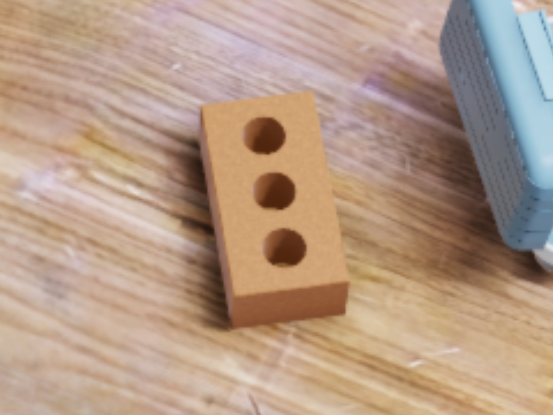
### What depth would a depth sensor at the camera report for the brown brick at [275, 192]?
roughly 1.43 m

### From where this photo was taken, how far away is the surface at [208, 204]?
roughly 1.45 m

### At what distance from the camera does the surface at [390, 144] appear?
roughly 1.46 m

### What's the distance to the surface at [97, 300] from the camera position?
roughly 1.42 m

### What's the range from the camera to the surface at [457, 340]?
roughly 1.42 m

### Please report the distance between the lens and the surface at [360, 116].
roughly 1.47 m

